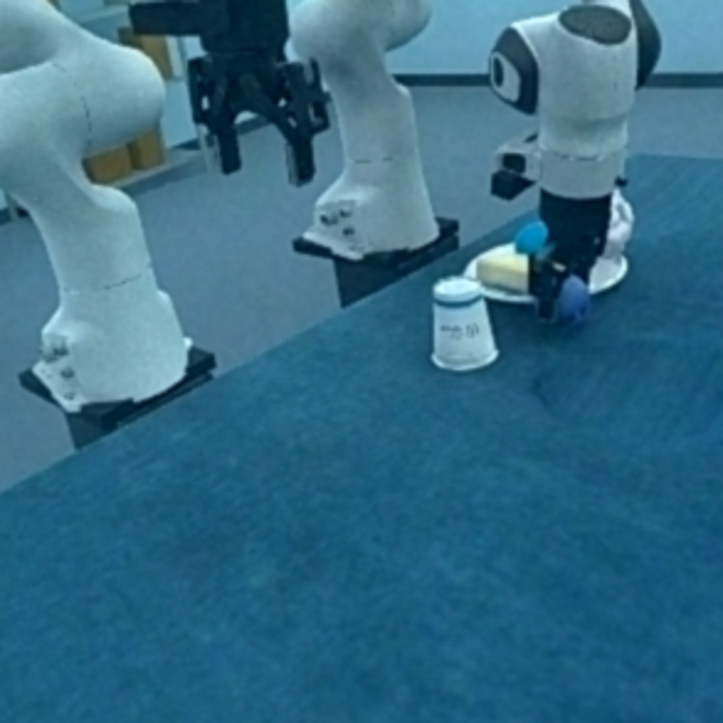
Input: Which has the lower depth value, the white cup seen at column 465, row 329 or pixel column 109, row 561?
Output: Pixel column 109, row 561.
Input: How far away from the viewer does pixel column 38, row 134 sit in centimetres?
Output: Approximately 89.9 centimeters.
Input: Work out how far pixel column 201, row 655 is from the camera's viewpoint. [centimetres]
Output: Approximately 70.9 centimeters.
